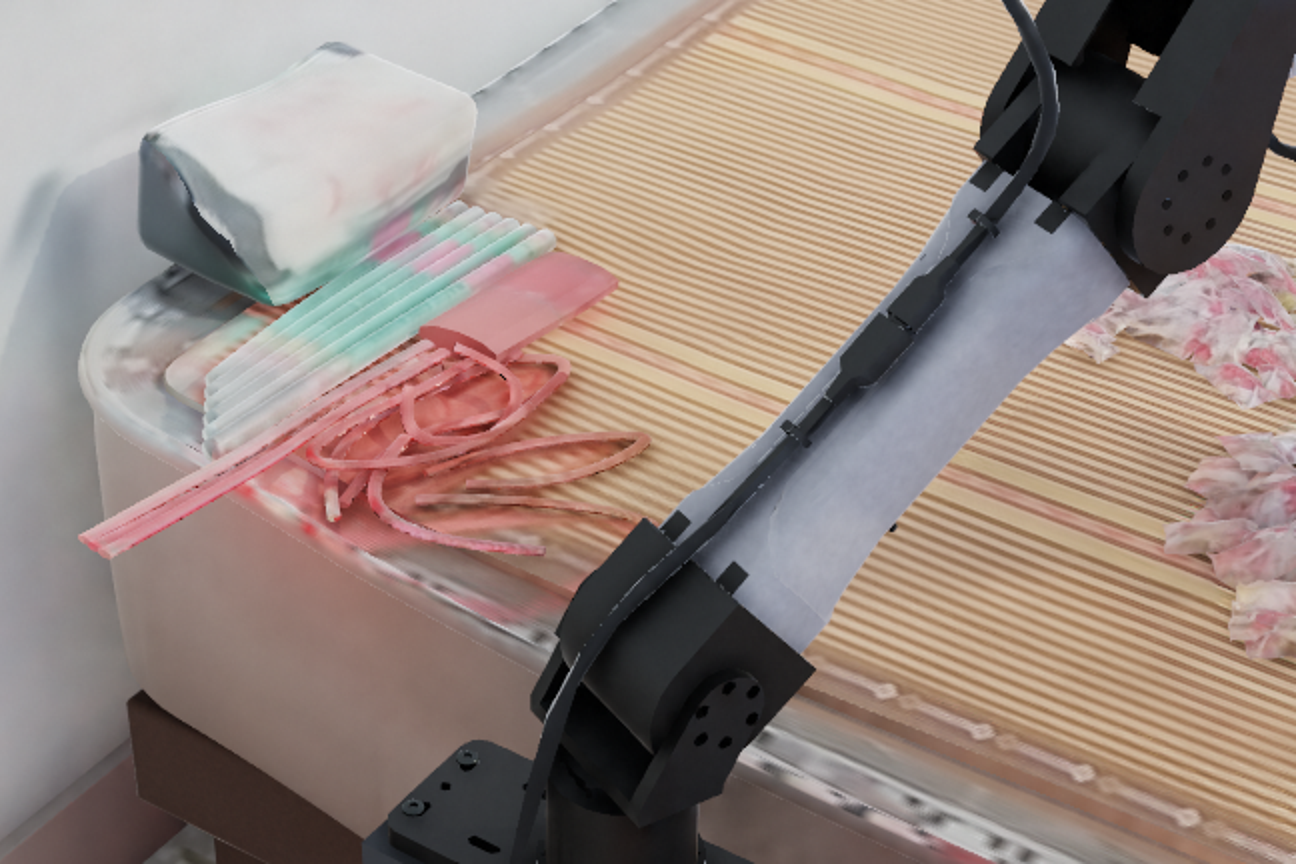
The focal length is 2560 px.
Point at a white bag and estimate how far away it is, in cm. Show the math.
Position in the image: (377, 125)
Edge pixels: (149, 249), (467, 94)
Span in the image = sqrt((467 - 149)^2 + (249 - 94)^2) = 354 px
Real span: about 20.8 cm
Distance = focal length * real span / span in the image = 2560 * 20.8 / 354 = 150.4 cm
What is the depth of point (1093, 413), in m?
1.35
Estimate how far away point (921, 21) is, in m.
1.74
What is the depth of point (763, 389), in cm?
135.8
